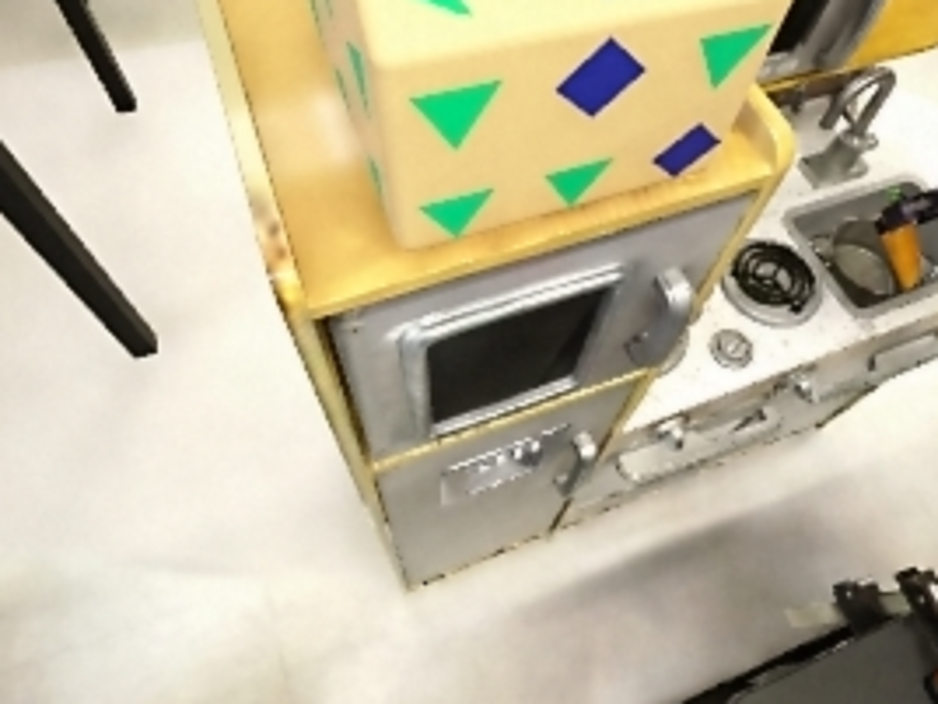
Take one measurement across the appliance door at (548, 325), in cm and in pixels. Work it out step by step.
Actual size: about 24.6 cm
Opposite edges: (350, 389), (706, 275)
Size in pixels = sqrt((706 - 350)^2 + (389 - 275)^2) = 374 px
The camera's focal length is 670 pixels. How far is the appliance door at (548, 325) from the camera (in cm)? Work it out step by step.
Depth = focal length * actual size / size in pixels = 670 * 24.6 / 374 = 44.1 cm
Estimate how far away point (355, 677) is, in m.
1.10
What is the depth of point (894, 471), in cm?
135.5
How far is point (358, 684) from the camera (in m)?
1.09
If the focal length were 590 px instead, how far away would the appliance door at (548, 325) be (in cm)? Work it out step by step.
Depth = focal length * actual size / size in pixels = 590 * 24.6 / 374 = 38.8 cm
